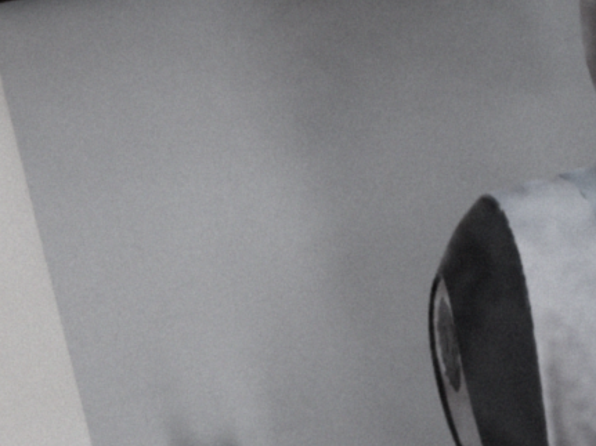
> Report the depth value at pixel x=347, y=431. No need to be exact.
About 81 cm.
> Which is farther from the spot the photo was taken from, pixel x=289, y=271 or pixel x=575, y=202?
Pixel x=289, y=271 is the more distant one.
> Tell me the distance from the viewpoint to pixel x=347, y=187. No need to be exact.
Depth: 83 cm.
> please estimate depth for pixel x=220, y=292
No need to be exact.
It's 82 cm away.
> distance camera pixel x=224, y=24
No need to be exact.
I'd say 85 cm.
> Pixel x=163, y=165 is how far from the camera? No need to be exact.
It's 83 cm away.
